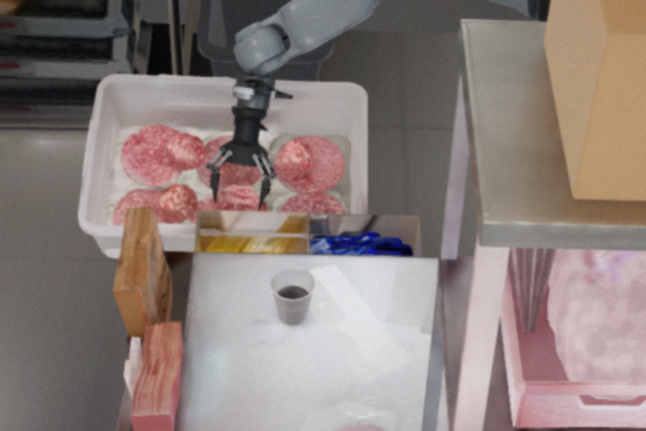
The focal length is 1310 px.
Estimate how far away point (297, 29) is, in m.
2.47
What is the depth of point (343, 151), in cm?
267.2
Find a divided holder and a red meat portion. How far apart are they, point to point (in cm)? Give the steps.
Divided holder: pixel (283, 221), depth: about 241.5 cm
Red meat portion: pixel (186, 156), depth: about 257.4 cm
Gap across the image: about 24.0 cm
Depth gap = 257.4 - 241.5 = 15.9 cm
Straight-line distance = sqrt(gap across the image^2 + depth gap^2) = sqrt(24.0^2 + 15.9^2) = 28.8 cm
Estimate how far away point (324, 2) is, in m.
2.47
